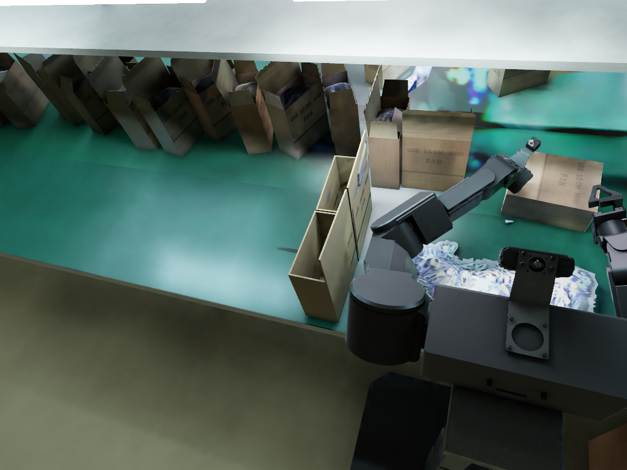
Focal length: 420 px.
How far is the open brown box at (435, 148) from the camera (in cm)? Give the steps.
Actual span ≈ 19.3 cm
Edges: (402, 149), (469, 148)
Span in the image = √((469 − 402)² + (149 − 148)²) = 67 px
Distance from the camera = focal length × actual span ÷ span in the image = 420 × 19.3 ÷ 67 = 121.0 cm
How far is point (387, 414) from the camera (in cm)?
146.3
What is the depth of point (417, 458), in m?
1.37
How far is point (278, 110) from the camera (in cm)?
141.9
